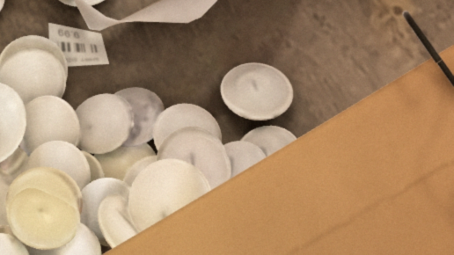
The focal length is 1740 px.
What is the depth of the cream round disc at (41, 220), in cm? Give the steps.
Real span ≈ 4.2 cm
Edges: (8, 206), (74, 235)
Span in pixels = √((74 − 8)² + (235 − 206)²) = 72 px
Distance from the camera = focal length × real span / span in pixels = 1740 × 4.2 / 72 = 101.5 cm
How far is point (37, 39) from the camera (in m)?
1.065
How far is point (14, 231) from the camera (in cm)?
98.5
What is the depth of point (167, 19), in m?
1.023
